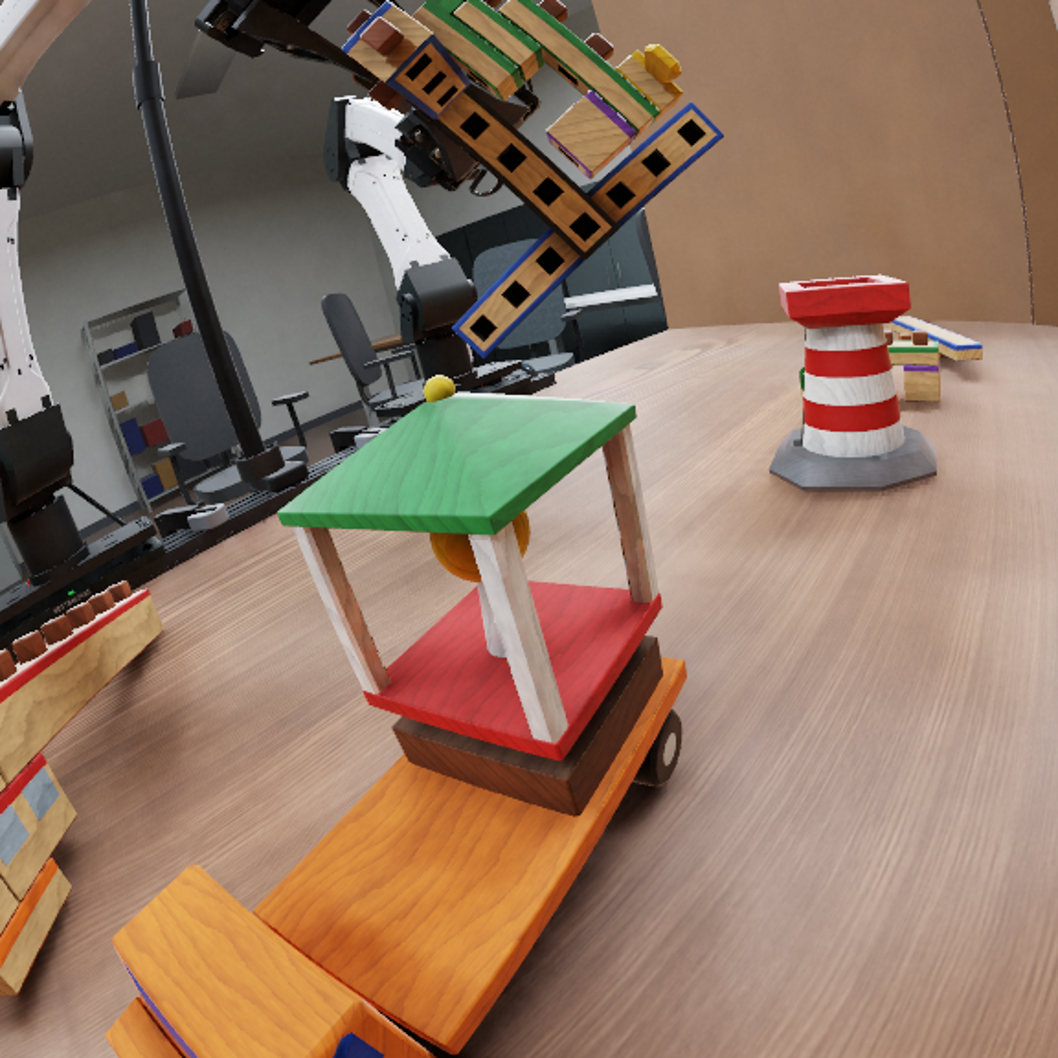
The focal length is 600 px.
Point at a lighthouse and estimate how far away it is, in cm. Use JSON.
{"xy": [849, 395], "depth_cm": 31.6}
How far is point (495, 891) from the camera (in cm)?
11.4
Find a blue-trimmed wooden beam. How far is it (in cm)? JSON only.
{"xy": [638, 191], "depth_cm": 34.1}
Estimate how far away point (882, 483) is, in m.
0.308
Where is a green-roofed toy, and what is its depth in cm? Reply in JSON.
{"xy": [491, 469], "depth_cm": 10.6}
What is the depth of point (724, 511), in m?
0.336
